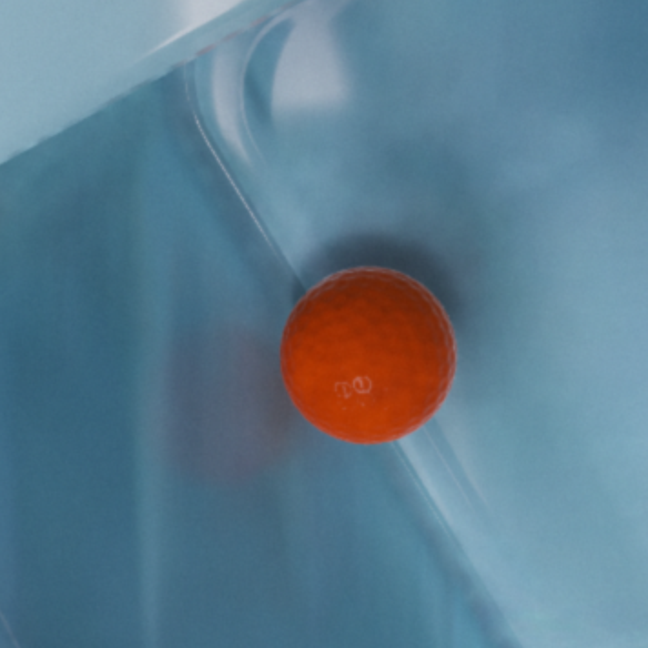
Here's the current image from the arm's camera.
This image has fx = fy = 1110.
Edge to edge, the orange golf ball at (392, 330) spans four centimetres.
